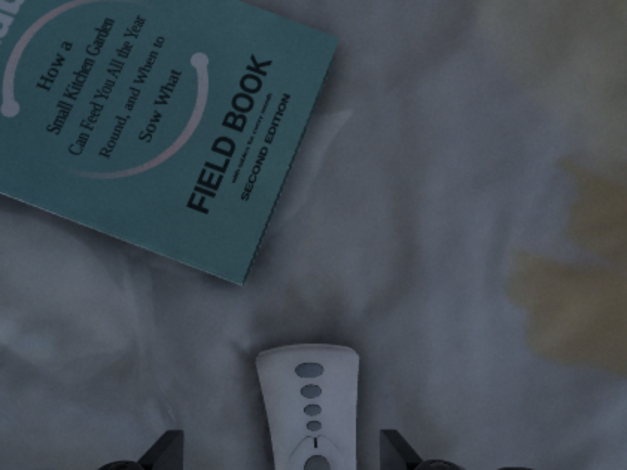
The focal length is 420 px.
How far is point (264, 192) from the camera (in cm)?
24.2
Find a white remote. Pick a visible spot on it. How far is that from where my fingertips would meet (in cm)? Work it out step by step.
Where the fingertips would meet: pixel (282, 449), depth ≈ 16.9 cm
White remote: pixel (294, 405), depth ≈ 23.3 cm
Ahead = object depth − fingertip depth = 23.3 − 16.9 = 6.4 cm
Right of the fingertips ≈ 0.5 cm
Down from the fingertips ≈ 0.4 cm
Straight-line distance = √(ahead² + right² + down²) = √(6.4² + 0.5² + 0.4²) = 6.4 cm
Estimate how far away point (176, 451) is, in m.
0.150
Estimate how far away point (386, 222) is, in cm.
27.0
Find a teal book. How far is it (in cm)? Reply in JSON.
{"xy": [198, 124], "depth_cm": 24.6}
